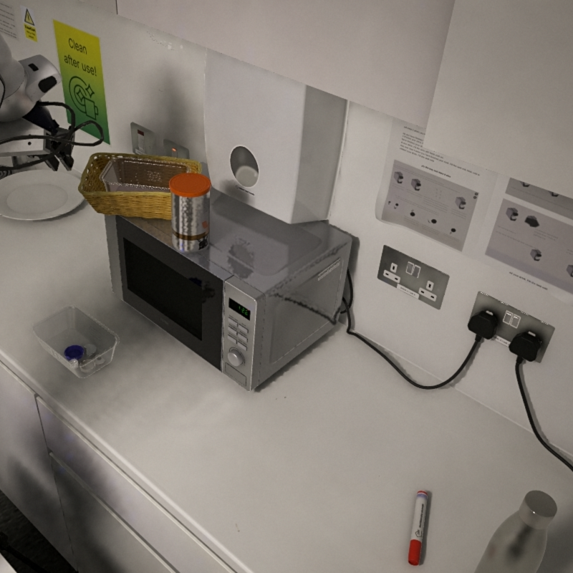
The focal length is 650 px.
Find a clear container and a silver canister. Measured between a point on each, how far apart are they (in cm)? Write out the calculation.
Clear container: at (66, 334), depth ≈ 140.9 cm
Silver canister: at (183, 230), depth ≈ 119.6 cm
Difference across the image ≈ 34.7 cm
Depth difference = 140.9 - 119.6 = 21.3 cm
Total distance = √(difference across the image² + depth difference²) = √(34.7² + 21.3²) = 40.7 cm
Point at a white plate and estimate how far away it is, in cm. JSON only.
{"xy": [31, 198], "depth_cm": 182.3}
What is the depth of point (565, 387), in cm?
116.4
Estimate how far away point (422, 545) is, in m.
1.064
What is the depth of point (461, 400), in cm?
131.7
